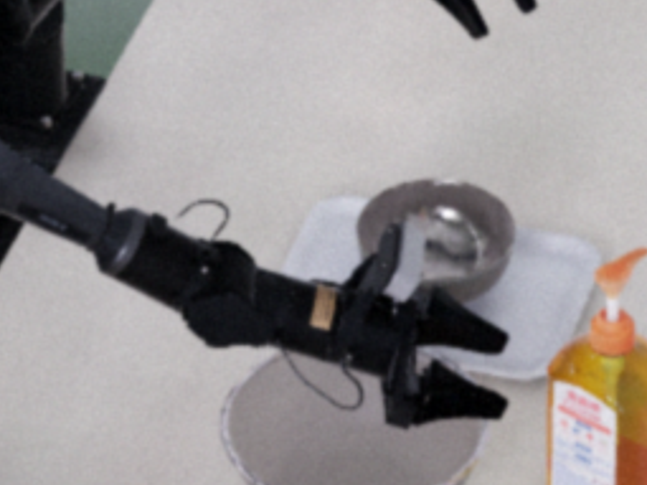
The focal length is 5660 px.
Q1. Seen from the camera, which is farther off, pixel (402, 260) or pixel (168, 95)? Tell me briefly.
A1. Out of pixel (402, 260) and pixel (168, 95), the one further from the camera is pixel (168, 95).

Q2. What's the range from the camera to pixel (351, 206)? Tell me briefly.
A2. Looking through the camera, pixel (351, 206) is about 4.93 m away.

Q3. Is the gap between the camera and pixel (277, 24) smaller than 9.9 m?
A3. Yes

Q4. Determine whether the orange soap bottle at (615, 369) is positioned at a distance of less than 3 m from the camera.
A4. No

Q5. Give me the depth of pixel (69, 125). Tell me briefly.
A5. The estimated depth of pixel (69, 125) from the camera is 4.99 m.

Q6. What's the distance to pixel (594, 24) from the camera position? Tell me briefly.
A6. The camera is separated from pixel (594, 24) by 5.15 m.

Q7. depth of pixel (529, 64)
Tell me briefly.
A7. Pixel (529, 64) appears at a camera distance of 5.10 m.

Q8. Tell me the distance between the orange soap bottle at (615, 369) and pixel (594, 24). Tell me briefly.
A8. The orange soap bottle at (615, 369) and pixel (594, 24) are 0.76 m apart.

